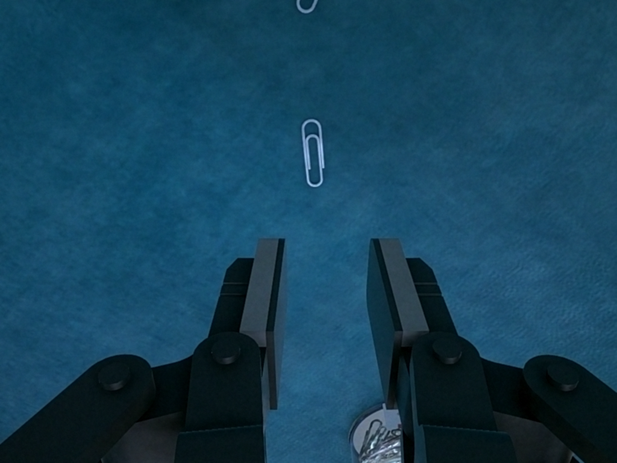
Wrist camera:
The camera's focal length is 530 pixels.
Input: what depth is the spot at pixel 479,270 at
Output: In this image, the depth of the spot at pixel 479,270 is roughly 23.4 centimetres.
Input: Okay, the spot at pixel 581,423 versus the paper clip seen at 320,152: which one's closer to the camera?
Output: Of the two, the spot at pixel 581,423 and the paper clip seen at 320,152, the one nearest the camera is the spot at pixel 581,423.
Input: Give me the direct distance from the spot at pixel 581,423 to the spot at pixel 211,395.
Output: Between the spot at pixel 581,423 and the spot at pixel 211,395, the distance is 5.8 centimetres.
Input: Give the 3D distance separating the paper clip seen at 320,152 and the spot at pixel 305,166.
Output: From the paper clip seen at 320,152 to the spot at pixel 305,166 it is 0.9 centimetres.
